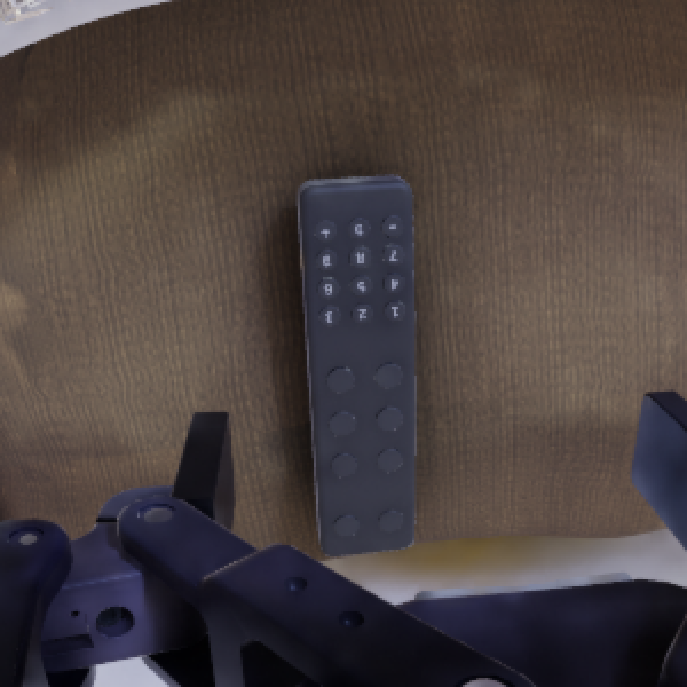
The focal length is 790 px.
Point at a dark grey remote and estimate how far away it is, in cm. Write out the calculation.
Location: (346, 372)
Edge pixels: (307, 368), (414, 362)
Apparent span = sqrt((414 - 307)^2 + (368 - 362)^2) = 107 px
Actual span: about 4.4 cm
Distance from the camera = focal length * actual span / apparent span = 790 * 4.4 / 107 = 32.5 cm
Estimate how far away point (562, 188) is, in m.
0.329
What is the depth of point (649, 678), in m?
0.076
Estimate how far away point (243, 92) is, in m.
0.306
